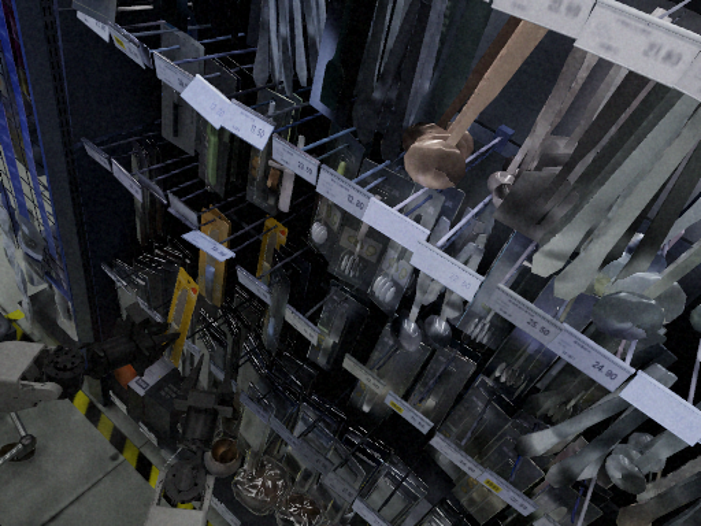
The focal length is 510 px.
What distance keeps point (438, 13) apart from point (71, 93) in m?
0.77

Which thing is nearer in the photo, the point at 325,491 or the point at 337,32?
the point at 337,32

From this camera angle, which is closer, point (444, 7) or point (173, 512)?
point (444, 7)

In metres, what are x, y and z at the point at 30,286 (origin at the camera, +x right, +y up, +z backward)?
(-1.324, -0.099, -2.099)

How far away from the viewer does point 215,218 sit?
107.1 centimetres

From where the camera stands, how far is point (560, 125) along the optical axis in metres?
0.93

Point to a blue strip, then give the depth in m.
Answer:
(10,58), 1.027 m

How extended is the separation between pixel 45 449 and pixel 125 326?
1098mm

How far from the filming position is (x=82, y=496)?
161.3cm

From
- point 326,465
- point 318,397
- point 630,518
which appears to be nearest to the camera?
point 630,518

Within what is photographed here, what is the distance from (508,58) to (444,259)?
253mm

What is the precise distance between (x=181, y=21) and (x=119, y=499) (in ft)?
4.82

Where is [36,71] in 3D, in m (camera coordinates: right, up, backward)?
(-0.619, 0.377, -0.999)

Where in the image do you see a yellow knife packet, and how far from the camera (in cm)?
[177,317], 100.8 cm

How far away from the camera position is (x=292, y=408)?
48.89 inches

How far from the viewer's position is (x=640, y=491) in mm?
684

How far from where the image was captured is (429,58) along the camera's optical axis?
0.71 metres

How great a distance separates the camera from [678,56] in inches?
16.04

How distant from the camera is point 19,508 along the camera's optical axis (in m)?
1.55
